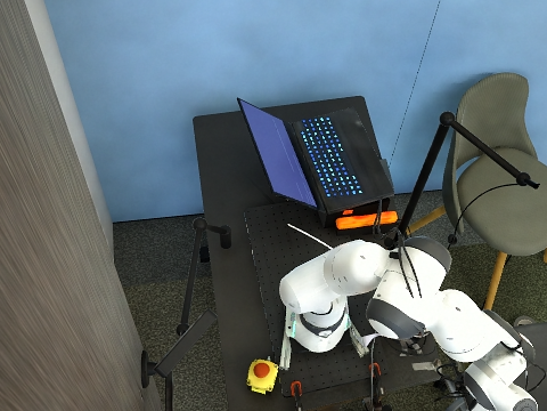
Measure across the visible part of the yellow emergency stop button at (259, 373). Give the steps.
Real size ≈ 7.8 cm
Edges: (248, 370), (276, 378)
Apparent size = √((276 - 248)² + (378 - 370)²) = 29 px
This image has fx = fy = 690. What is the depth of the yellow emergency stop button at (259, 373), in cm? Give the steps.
Depth = focal length · real size / apparent size = 690 · 7.8 / 29 = 185.6 cm
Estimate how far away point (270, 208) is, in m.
2.164
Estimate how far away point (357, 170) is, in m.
2.134
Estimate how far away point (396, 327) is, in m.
1.314
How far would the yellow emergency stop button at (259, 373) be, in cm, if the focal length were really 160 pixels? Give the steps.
Depth = focal length · real size / apparent size = 160 · 7.8 / 29 = 43.0 cm
